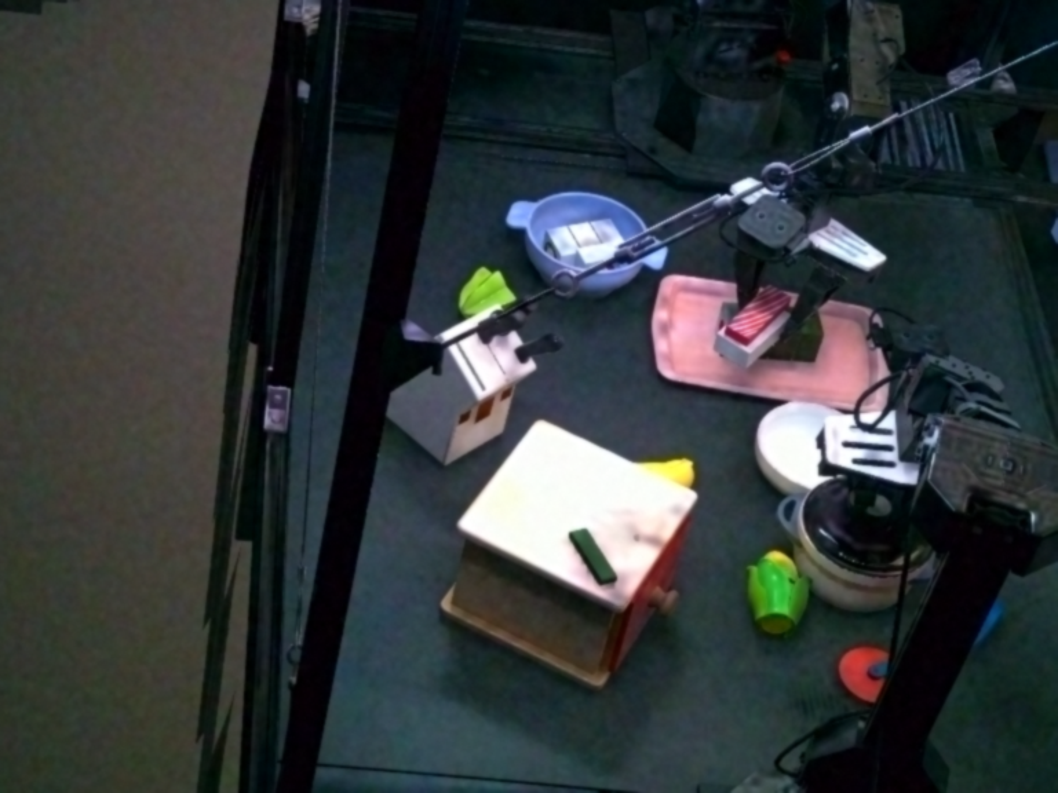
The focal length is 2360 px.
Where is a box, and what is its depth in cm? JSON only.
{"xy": [550, 617], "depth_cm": 188.9}
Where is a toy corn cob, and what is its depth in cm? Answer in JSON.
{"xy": [766, 591], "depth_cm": 197.4}
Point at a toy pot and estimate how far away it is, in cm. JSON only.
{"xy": [846, 596], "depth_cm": 199.9}
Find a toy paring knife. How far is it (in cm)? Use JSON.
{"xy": [526, 351], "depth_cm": 199.9}
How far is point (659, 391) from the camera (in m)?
2.179
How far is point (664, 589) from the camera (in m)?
1.970
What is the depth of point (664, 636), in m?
1.965
